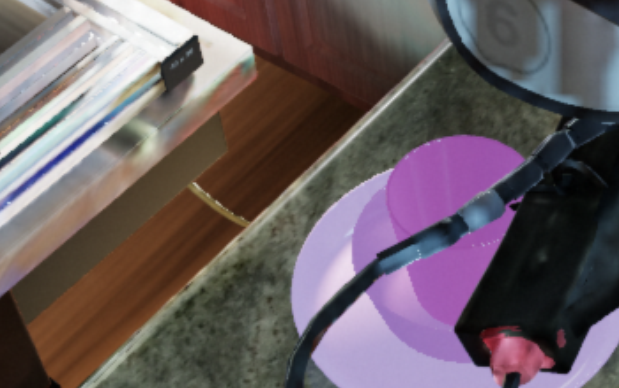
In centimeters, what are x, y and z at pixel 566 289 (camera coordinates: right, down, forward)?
(8.5, 3.2, 49.8)

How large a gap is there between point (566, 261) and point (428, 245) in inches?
1.87

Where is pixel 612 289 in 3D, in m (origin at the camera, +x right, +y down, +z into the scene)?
(0.101, 0.032, 0.502)

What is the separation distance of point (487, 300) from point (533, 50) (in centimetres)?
10.0

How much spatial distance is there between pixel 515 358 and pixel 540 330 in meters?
0.012

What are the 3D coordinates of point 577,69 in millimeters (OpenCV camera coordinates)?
(78, -36, 439)

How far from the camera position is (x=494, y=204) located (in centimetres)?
50.2

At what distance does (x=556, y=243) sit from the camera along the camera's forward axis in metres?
0.516

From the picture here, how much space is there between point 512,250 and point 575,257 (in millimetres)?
25

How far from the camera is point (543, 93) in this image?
456 mm

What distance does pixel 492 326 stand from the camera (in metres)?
0.499

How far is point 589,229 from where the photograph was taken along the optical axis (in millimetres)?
514

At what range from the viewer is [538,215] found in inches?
20.85

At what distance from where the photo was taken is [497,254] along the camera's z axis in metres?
0.524

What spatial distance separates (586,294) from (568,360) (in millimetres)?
22

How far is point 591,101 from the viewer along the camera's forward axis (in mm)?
445

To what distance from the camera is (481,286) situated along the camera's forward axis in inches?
20.29
